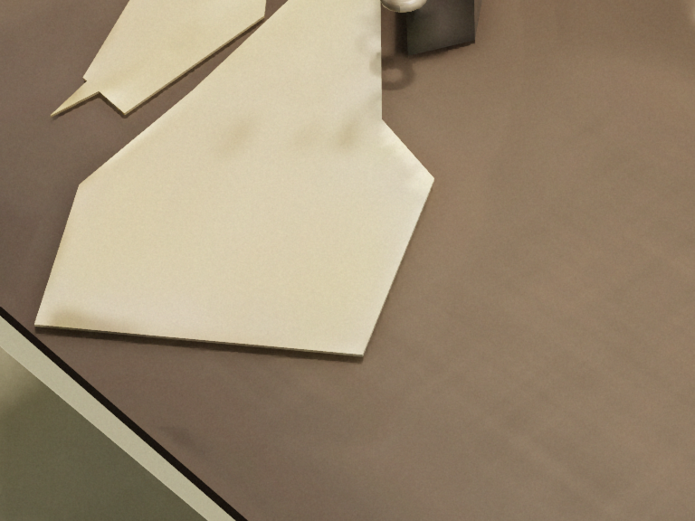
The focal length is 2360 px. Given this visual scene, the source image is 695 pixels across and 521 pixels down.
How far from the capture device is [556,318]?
0.473 m

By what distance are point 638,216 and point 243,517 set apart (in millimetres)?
112

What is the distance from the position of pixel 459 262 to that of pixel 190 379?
0.204 feet

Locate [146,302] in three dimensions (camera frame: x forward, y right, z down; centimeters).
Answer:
(47.9, -4.1, 0.9)

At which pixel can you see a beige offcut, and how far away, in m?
(139, 58), 0.539 m

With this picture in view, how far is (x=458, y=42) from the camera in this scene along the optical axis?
21.18 inches

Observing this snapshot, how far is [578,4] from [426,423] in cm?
13.6

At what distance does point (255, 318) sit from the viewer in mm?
474

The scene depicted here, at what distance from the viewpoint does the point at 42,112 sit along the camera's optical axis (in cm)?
52.9

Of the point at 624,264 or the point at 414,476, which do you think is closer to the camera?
the point at 414,476

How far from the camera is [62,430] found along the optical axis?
125.3cm

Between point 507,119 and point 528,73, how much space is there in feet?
0.055

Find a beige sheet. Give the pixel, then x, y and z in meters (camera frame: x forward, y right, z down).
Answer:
(208,247), at (0.490, -0.029, -0.003)

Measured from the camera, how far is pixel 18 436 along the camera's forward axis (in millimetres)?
1251

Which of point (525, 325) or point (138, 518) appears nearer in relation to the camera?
point (525, 325)

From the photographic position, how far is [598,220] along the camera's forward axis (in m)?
0.493

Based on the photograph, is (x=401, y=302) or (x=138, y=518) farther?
(x=138, y=518)

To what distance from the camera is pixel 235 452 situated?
45.1 centimetres

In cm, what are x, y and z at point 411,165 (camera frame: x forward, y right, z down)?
(50.6, 1.4, -2.0)
